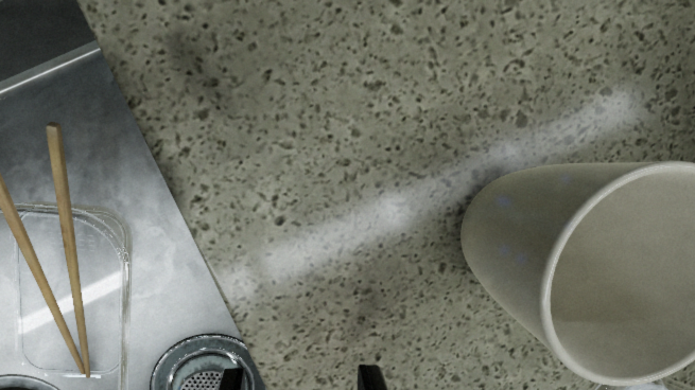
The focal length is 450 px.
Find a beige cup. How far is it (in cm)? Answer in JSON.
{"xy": [566, 253], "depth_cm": 25.4}
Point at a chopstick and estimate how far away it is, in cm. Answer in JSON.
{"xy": [56, 151], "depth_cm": 25.9}
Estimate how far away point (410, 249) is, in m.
0.26
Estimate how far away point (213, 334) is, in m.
0.42
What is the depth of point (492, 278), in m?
0.21
